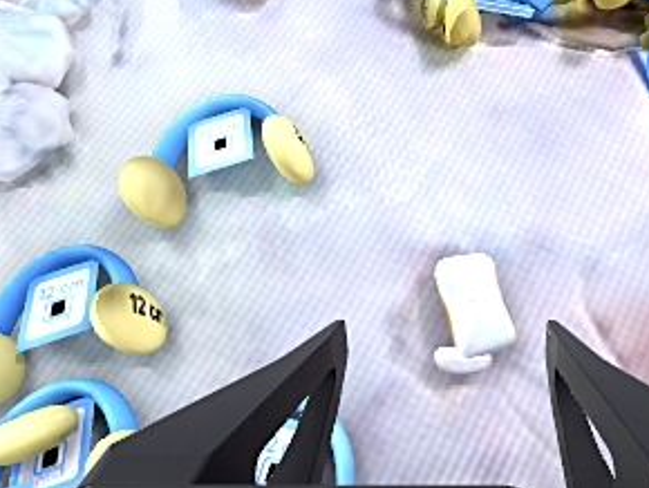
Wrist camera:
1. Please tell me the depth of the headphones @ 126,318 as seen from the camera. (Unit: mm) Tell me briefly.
Looking through the camera, the headphones @ 126,318 is about 314 millimetres away.
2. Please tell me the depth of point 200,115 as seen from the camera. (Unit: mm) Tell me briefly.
Looking through the camera, point 200,115 is about 360 millimetres away.
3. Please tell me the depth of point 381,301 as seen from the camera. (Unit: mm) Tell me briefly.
Looking through the camera, point 381,301 is about 318 millimetres away.
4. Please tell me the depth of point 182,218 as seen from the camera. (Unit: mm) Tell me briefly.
Looking through the camera, point 182,218 is about 358 millimetres away.
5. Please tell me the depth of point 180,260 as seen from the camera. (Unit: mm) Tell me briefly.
Looking through the camera, point 180,260 is about 362 millimetres away.
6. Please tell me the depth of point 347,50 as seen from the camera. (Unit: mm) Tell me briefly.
Looking through the camera, point 347,50 is about 355 millimetres away.
